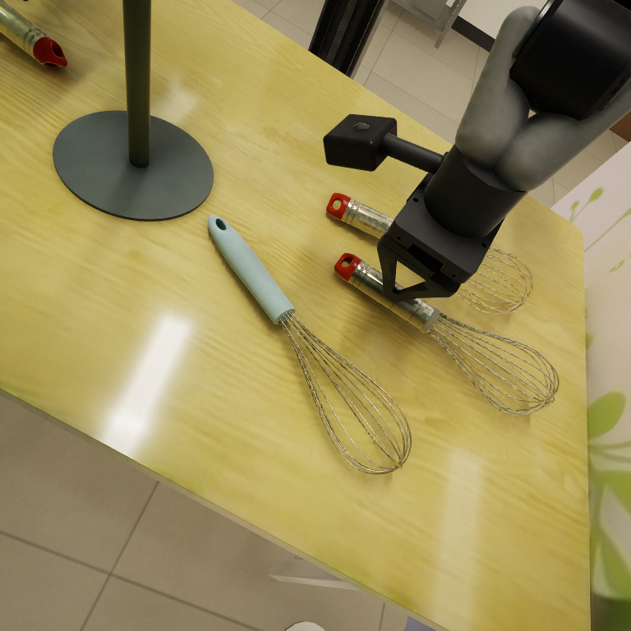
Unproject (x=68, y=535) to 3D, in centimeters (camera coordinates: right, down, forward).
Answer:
(-49.4, 44.0, 83.3)

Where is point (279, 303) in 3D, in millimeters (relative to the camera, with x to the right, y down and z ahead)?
(-30, -10, 350)

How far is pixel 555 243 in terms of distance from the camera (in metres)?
0.61

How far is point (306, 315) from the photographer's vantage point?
38.9cm

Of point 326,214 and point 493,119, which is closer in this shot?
point 493,119

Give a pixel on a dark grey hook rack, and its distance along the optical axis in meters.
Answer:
(122,172), 0.386 meters

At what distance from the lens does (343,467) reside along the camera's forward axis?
0.33 metres

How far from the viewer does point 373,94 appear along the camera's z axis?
63.1cm

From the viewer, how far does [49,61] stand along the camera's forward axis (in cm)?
40.5

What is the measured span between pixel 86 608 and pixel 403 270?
870mm

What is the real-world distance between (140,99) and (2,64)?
185 mm

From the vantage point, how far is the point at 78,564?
81.7 centimetres

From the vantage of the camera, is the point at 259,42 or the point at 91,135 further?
the point at 259,42

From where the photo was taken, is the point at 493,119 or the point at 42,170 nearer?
the point at 493,119

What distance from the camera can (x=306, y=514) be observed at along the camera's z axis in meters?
0.30

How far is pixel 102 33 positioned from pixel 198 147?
193 millimetres

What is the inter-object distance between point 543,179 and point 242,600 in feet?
3.22

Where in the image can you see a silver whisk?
[423, 319]

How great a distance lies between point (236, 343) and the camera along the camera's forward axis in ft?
1.15
